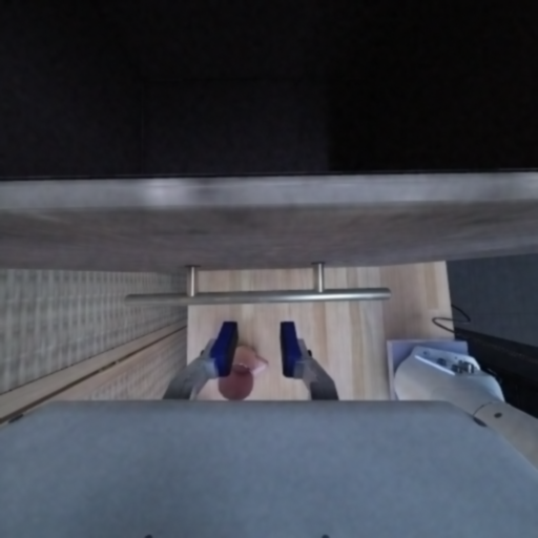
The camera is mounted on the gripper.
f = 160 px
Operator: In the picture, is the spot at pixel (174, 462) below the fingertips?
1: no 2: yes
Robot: 2
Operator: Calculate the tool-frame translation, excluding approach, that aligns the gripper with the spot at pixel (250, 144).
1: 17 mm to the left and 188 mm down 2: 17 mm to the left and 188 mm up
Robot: 2
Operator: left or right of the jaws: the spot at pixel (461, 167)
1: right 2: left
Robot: 1
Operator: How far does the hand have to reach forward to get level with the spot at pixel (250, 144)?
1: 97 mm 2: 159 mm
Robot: 2
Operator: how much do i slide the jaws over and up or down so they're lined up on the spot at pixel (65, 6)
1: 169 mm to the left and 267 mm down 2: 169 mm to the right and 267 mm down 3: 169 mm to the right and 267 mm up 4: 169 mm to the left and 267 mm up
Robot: 4
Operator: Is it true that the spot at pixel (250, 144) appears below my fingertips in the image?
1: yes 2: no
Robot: 2
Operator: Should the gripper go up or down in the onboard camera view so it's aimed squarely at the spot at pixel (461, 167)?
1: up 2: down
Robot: 1
